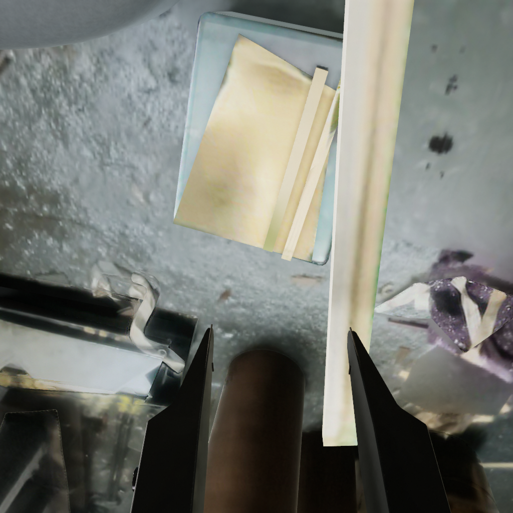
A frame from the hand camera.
Taken left-right from the claw, the pale wooden slat at [382, 36] is located 2.2cm to the right.
The side-to-side move that centers the gripper on the pale blue-grey box at [312, 43] is 5.6cm to the right.
With respect to the gripper tips, the lateral displacement of the tan sheet at [260, 138] is 0.2cm to the left.
